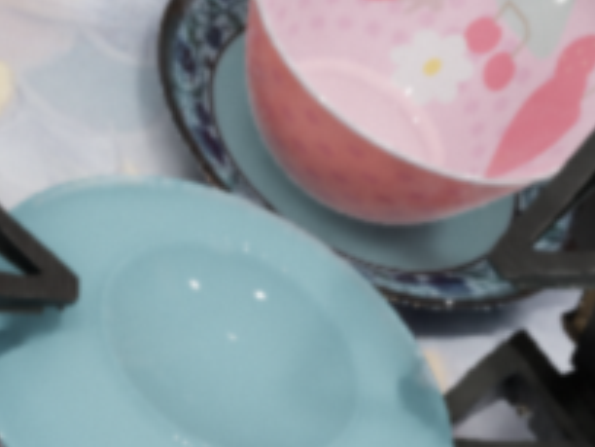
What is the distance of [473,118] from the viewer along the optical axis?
1.81 meters

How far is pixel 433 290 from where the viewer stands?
1.76 meters

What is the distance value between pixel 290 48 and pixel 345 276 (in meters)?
0.16

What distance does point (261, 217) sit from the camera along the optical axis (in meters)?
1.66

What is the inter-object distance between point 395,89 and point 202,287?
0.22 m

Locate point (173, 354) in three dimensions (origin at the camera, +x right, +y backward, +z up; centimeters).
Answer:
(-4.1, -159.6, -4.3)

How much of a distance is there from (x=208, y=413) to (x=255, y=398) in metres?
0.02

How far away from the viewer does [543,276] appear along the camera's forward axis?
1584mm

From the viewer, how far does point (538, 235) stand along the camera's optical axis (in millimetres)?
1594

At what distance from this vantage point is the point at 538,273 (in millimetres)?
1583

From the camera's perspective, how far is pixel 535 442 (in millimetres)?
1665

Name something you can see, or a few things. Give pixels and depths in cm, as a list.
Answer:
- blue green plate (269, 398): 160.1 cm
- pink bowl (386, 118): 181.6 cm

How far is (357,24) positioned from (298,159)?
0.294 ft

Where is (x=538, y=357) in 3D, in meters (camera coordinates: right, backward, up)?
(0.085, -1.701, -0.047)

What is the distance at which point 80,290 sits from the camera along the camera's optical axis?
159.6cm
